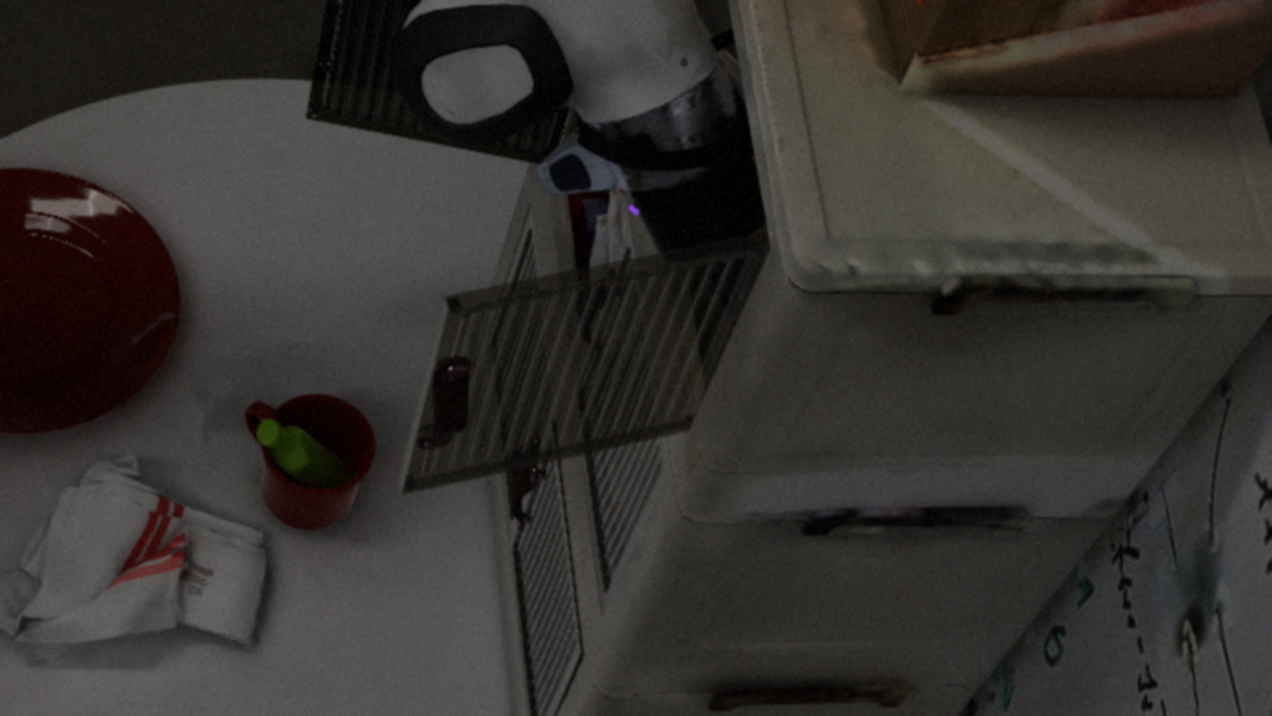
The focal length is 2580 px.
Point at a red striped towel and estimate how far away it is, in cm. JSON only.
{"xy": [144, 542], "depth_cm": 206.1}
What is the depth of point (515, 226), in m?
2.103
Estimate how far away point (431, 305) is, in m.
2.279
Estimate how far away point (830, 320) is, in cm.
140.7
